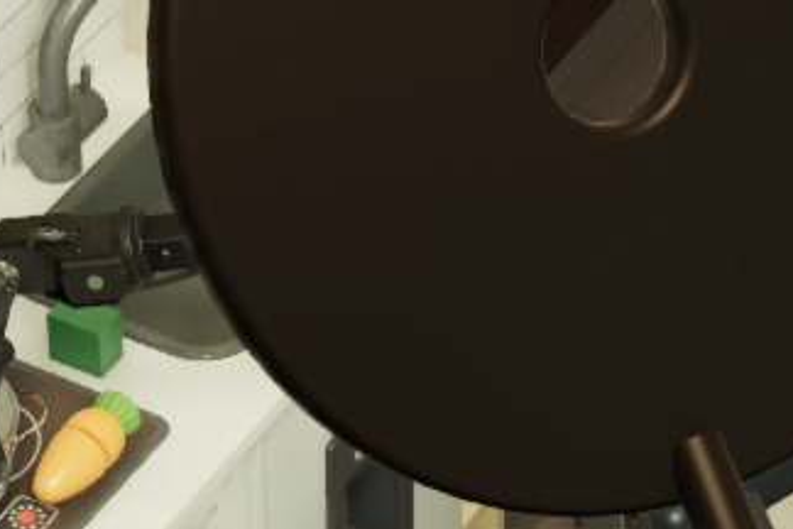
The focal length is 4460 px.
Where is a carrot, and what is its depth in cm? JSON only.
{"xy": [72, 459], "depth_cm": 268.2}
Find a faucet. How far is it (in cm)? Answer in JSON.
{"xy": [55, 33], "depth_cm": 284.6}
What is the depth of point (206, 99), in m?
1.532
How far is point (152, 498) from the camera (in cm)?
271.5
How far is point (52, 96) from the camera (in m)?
2.874
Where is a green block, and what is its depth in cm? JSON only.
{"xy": [94, 348], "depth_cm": 277.1}
